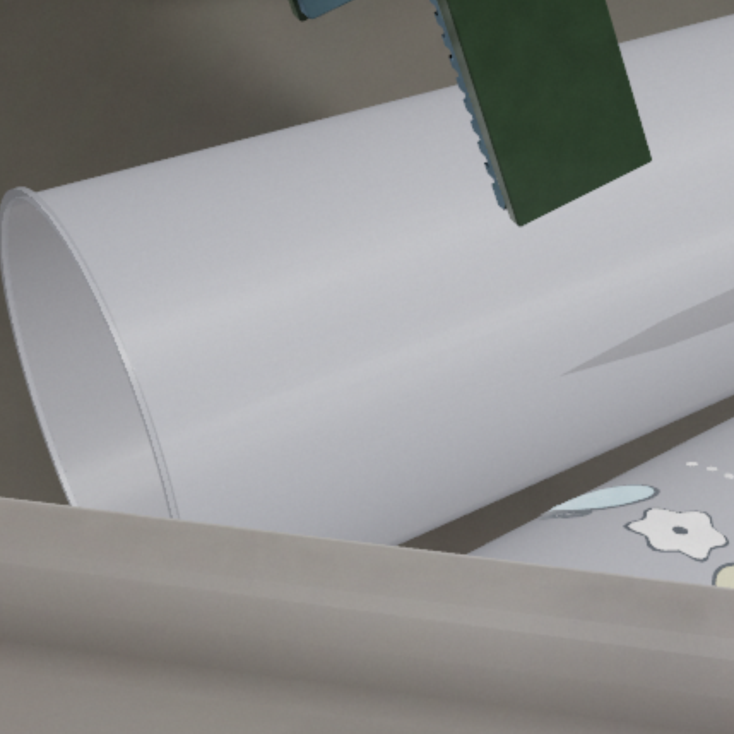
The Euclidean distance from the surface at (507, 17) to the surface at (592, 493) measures 7.8 centimetres.
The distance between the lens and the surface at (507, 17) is 73.6 centimetres.
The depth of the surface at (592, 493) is 76.0 centimetres.
